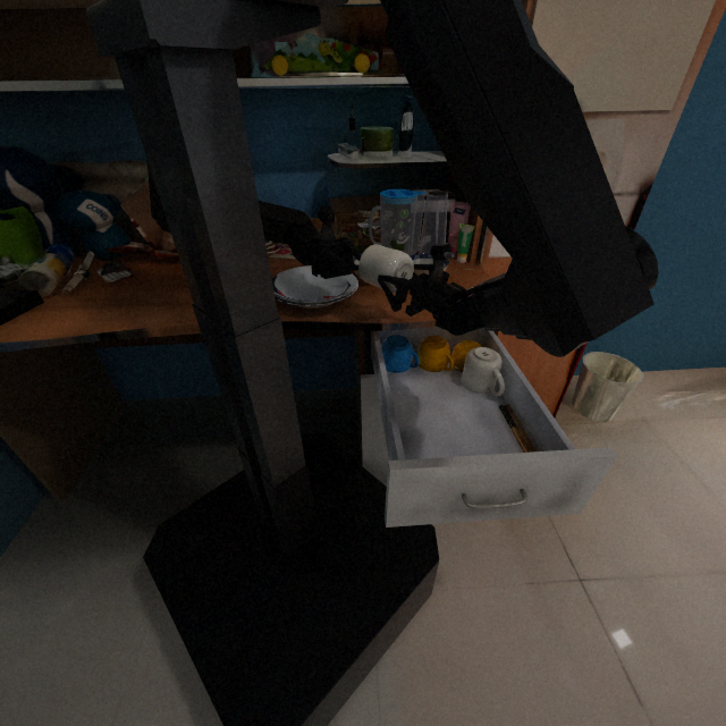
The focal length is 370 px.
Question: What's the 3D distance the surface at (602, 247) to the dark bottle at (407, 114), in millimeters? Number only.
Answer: 980

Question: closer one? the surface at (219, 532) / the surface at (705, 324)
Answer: surface at (219, 532)

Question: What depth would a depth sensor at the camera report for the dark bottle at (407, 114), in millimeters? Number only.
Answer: 1065

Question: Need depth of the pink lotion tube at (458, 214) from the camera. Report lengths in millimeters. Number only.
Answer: 1108

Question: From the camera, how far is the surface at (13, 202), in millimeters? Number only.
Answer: 1042

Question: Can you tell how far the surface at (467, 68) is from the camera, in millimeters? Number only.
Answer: 273

